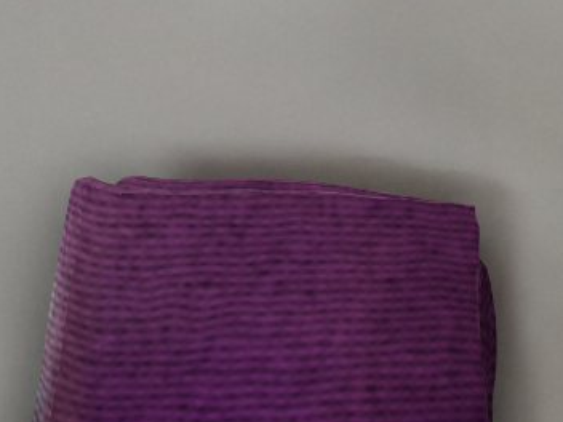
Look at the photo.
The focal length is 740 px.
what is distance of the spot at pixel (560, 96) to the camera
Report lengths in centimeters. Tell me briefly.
14.9 cm.
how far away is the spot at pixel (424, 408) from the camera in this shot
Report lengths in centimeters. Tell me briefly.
The spot at pixel (424, 408) sits about 10.8 cm away.
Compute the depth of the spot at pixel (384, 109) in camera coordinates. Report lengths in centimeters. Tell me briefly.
Around 14.7 cm.
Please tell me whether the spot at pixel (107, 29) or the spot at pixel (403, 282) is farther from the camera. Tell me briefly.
That would be the spot at pixel (107, 29).
